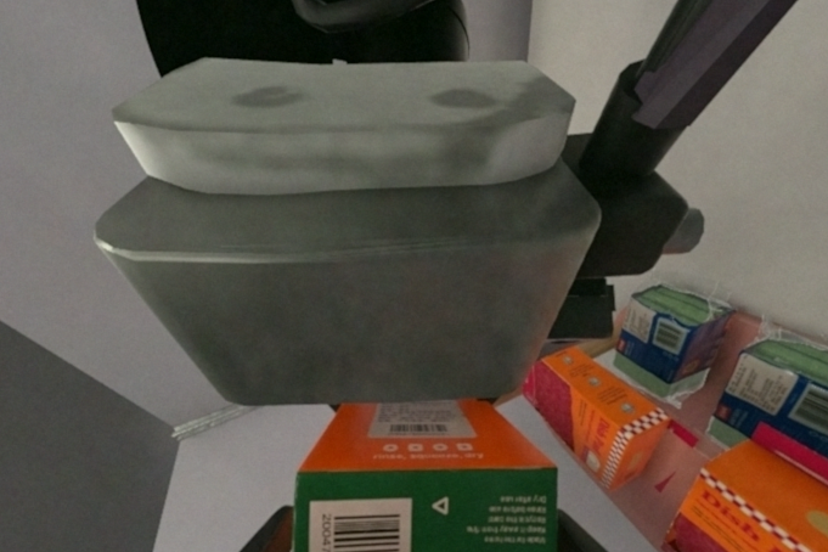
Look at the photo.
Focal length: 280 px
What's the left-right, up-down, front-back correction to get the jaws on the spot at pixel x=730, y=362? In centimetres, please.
Right by 37 cm, then up by 3 cm, then forward by 23 cm.

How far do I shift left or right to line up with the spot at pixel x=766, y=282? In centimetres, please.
Right by 36 cm.

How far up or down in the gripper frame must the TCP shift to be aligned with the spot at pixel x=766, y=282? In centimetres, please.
Up by 12 cm.

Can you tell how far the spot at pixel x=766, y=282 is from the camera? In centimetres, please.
29 cm.

